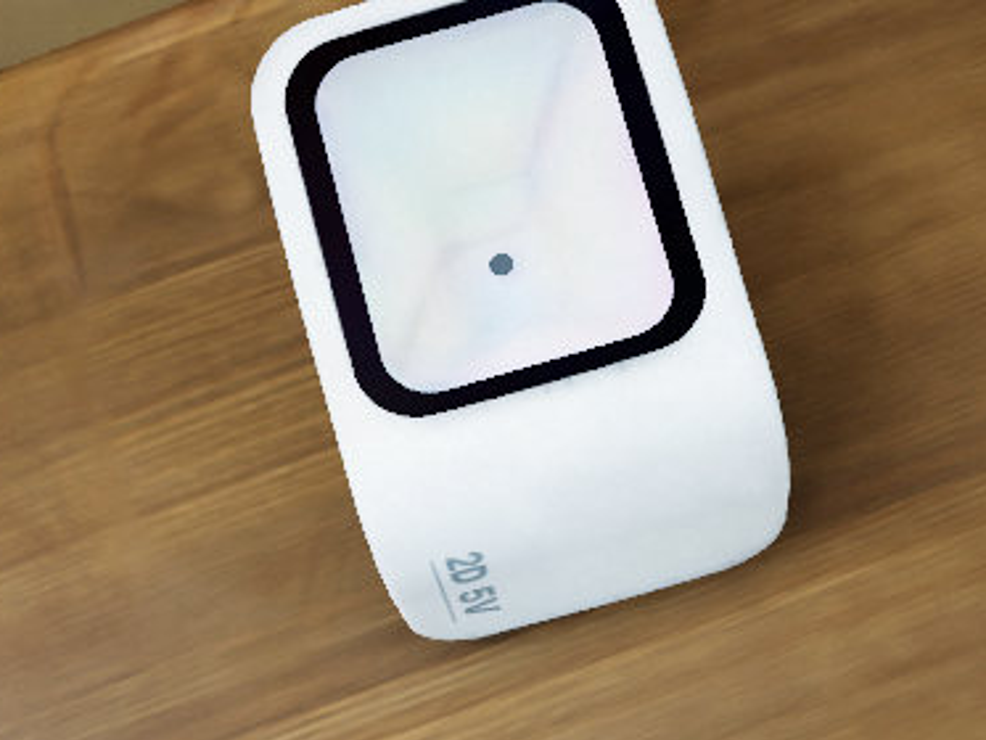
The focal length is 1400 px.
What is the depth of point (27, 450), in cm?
36.7
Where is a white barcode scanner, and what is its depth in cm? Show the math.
Pixel: (596, 350)
Edges: (312, 351), (729, 235)
Span in the image = sqrt((729 - 312)^2 + (351 - 235)^2) = 433 px
Actual span: about 8.7 cm
Depth = focal length * actual span / span in the image = 1400 * 8.7 / 433 = 28.1 cm
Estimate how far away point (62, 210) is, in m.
0.401
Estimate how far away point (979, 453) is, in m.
0.330
